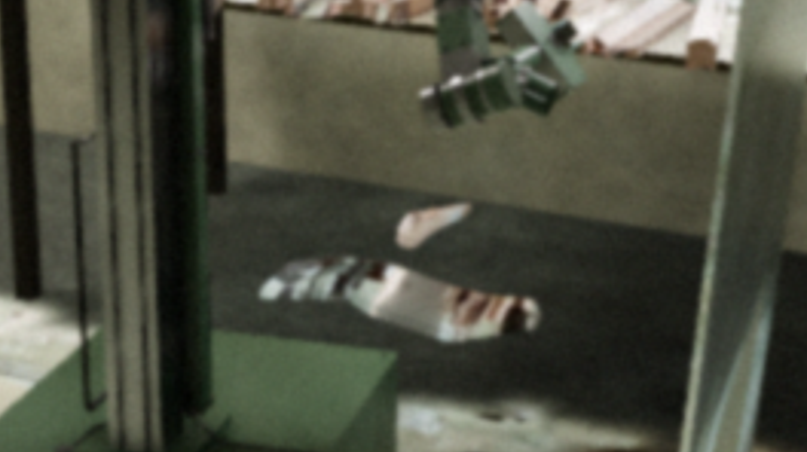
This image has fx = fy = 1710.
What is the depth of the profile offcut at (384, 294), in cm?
330.8
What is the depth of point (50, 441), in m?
2.488
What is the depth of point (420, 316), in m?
3.126
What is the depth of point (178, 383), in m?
2.464
